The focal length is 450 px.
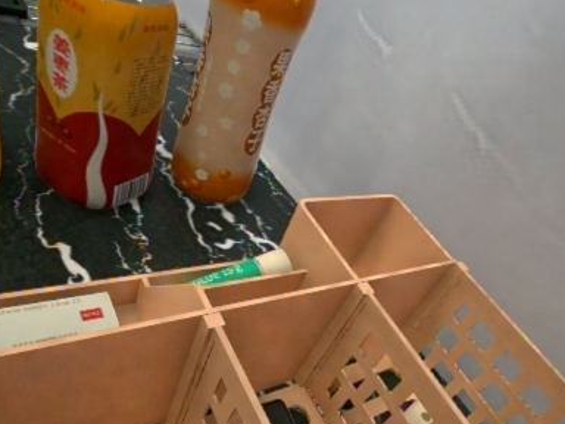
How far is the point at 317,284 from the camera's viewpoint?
9.42 inches

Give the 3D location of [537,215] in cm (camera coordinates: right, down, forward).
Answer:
(16.8, 0.3, 28.8)

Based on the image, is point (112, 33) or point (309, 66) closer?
point (112, 33)

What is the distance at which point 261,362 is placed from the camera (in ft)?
0.717

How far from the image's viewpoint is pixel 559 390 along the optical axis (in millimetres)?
212

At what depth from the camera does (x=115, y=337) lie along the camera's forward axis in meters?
0.147

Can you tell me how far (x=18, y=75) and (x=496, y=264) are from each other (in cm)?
42.5

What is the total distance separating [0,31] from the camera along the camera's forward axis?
46.2 centimetres

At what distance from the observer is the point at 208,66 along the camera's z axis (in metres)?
0.310

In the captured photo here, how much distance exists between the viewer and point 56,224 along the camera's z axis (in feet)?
0.961

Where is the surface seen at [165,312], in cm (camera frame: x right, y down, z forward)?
(-5.4, 4.7, 20.3)

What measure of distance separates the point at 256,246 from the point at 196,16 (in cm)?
43.5

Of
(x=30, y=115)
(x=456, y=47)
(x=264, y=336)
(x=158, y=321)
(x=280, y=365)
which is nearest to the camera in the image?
(x=158, y=321)

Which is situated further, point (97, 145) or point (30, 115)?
point (30, 115)

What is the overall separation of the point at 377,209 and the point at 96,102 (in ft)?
0.596

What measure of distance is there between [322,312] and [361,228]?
0.101 metres

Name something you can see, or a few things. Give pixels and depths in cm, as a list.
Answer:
- light orange file organizer (345, 256): 31.6 cm
- orange plastic bottle (269, 30): 28.6 cm

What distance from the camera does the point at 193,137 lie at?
1.102ft
